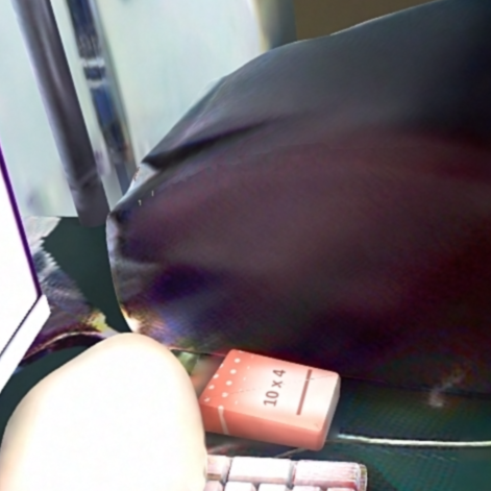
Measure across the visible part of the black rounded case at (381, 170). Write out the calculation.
Real span: about 25.0 cm
Endpoints: (340, 31), (447, 390)
Apparent span = sqrt((447 - 340)^2 + (390 - 31)^2) = 375 px
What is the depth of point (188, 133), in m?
0.533
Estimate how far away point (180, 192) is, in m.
0.484
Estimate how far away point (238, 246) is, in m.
0.491
